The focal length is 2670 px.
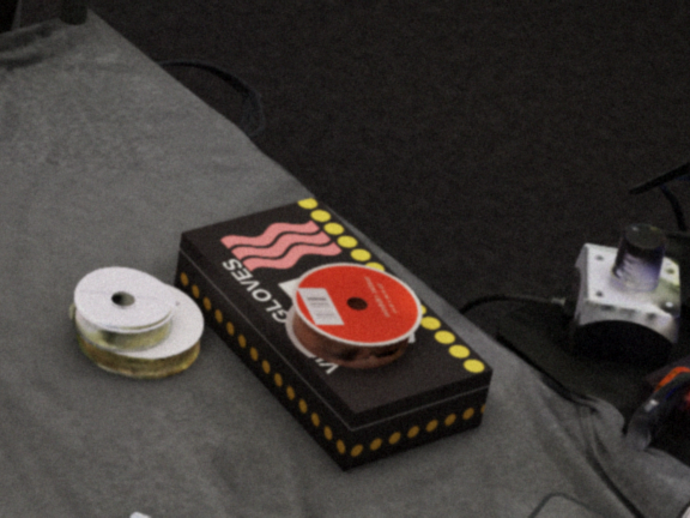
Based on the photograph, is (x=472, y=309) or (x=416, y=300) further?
(x=472, y=309)

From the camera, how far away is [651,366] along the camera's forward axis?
7.099 ft

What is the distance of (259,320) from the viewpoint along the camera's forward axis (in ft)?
6.686

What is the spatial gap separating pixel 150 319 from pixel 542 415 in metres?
0.316

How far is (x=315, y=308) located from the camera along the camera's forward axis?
2007mm

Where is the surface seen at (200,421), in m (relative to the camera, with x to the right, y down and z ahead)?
(-0.109, 0.122, 2.009)

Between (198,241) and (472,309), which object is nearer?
(198,241)

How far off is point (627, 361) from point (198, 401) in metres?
0.367

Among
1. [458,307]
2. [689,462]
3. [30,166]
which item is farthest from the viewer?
[458,307]

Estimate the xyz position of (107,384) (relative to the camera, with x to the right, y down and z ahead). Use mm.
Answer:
(-180, 95, 2025)

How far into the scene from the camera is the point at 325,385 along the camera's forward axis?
1984 millimetres

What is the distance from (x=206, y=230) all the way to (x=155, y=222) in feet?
0.334

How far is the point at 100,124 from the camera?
2.298 meters

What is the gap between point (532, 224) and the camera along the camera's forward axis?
11.660 ft

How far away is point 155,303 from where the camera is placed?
204.4 centimetres

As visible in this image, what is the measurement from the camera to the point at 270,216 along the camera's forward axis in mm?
2140

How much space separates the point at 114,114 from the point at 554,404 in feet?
1.593
